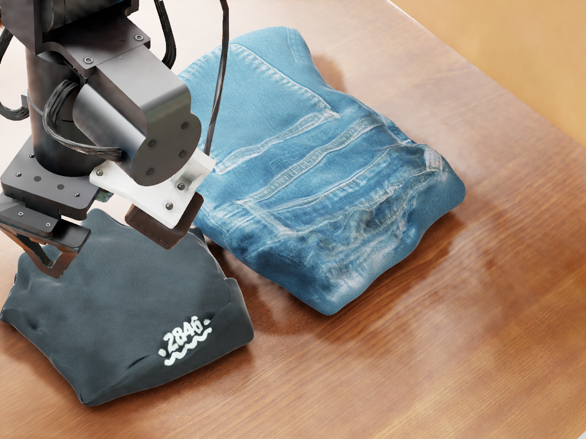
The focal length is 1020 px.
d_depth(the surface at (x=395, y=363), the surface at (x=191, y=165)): 15.0 cm
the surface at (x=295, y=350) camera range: 86.5 cm
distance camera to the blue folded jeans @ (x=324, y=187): 93.9 cm
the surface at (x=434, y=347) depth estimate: 88.9 cm
